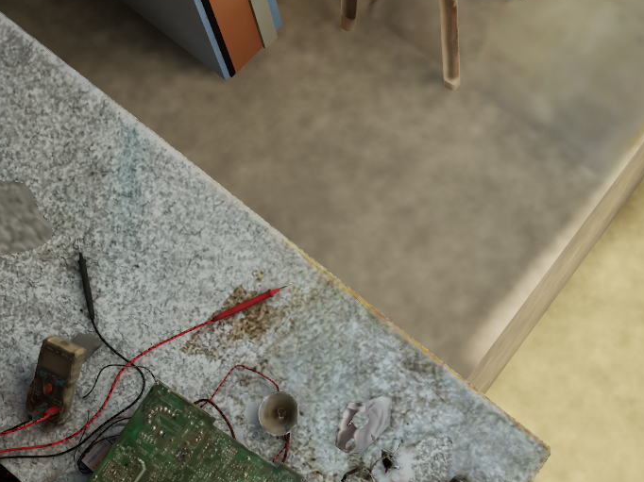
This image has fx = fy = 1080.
depth from camera for the crumpled scrap near (374,429)
Approximately 1.46 m.
how far past the grey-brown round cup near (275,408) is the spot at (459,87), depth-wise
Approximately 1.02 m.
Not the pixel distance, the real one: how far is the crumpled scrap near (374,429) from the digital multimeter near (54,378)?
Approximately 0.44 m.
Which is closest to the camera between the spot at (97,400) and the spot at (626,274)?
The spot at (97,400).
depth of the digital multimeter near (54,378)
Approximately 1.49 m.
What's the range from the camera to the spot at (66,310)?
Approximately 1.58 m.
Estimate the distance from the camera to the spot at (554,339).
Approximately 2.70 m.
In three-dimensional space, how far apart are the spot at (554,339) and the grey-brown round cup near (275,408)?
Approximately 1.39 m.
